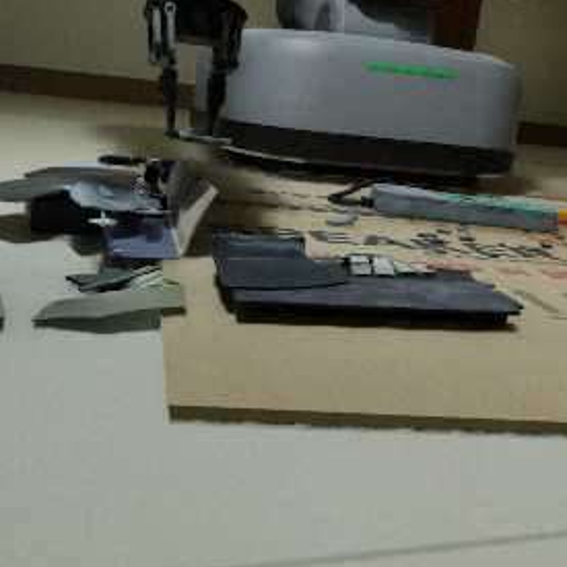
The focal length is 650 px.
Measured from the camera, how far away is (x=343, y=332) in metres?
0.421

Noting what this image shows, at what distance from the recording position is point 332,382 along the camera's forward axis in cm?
35.1

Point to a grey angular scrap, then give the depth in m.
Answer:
(145, 293), 0.417 m

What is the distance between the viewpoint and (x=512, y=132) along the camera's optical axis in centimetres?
119.3

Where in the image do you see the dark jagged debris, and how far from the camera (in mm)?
(314, 285), 449 mm

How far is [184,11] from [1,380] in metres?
0.371

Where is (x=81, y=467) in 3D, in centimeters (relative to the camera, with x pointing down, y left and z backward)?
(7.1, 8.0, -26.2)

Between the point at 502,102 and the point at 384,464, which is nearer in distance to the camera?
the point at 384,464

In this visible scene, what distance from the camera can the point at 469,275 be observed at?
54.4 cm

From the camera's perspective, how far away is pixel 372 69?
1.047 meters

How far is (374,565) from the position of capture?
239 mm

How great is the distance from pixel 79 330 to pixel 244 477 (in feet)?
0.525

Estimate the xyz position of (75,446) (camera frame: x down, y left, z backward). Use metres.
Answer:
(0.067, 0.087, -0.274)

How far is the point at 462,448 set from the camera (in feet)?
1.062

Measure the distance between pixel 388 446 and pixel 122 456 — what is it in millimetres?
121

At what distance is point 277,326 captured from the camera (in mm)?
415

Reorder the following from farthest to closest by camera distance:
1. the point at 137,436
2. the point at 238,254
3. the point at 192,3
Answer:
1. the point at 192,3
2. the point at 238,254
3. the point at 137,436

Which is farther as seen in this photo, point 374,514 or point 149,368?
point 149,368

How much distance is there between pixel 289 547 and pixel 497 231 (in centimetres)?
66.8

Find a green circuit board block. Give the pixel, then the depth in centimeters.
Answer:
[520, 215], 84.5 centimeters
